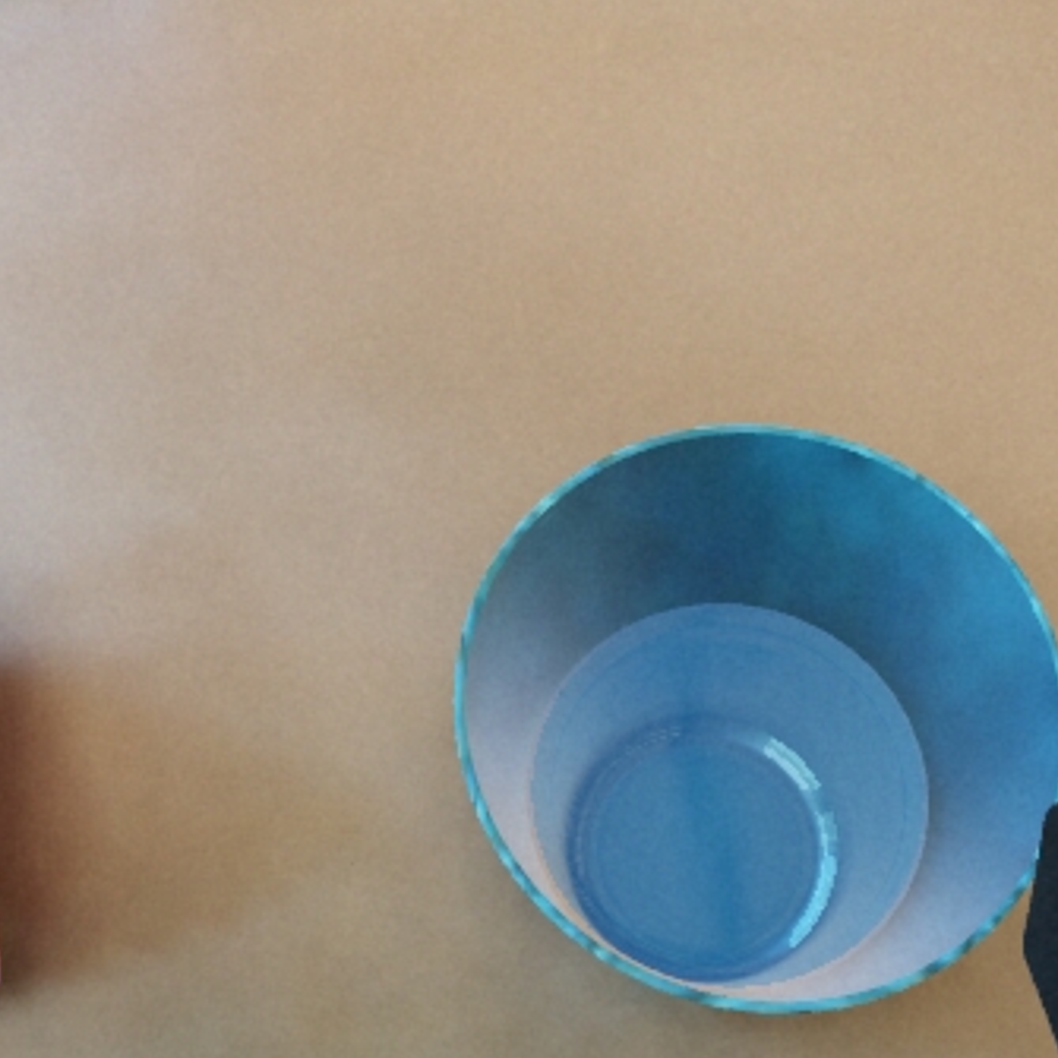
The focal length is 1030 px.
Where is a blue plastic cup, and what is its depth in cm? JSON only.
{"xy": [870, 696], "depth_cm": 16.7}
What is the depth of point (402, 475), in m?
0.238
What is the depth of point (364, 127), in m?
0.295
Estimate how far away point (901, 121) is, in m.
0.294
